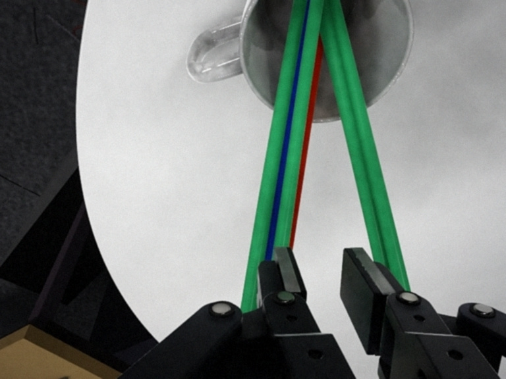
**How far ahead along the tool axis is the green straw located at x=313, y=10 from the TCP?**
Still 4.3 inches.

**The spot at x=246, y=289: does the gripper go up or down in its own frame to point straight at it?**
It's down.

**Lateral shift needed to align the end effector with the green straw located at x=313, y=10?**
Estimate: 0.6 inches right.

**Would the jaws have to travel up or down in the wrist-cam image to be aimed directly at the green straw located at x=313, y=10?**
Up.

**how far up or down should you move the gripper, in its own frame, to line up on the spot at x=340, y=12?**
4.3 inches up relative to the gripper axis.

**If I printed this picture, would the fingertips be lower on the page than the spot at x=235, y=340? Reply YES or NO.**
NO.

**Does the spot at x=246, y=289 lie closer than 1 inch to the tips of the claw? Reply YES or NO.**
NO

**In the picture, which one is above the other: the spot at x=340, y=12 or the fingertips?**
The spot at x=340, y=12 appears above the fingertips in the picture.

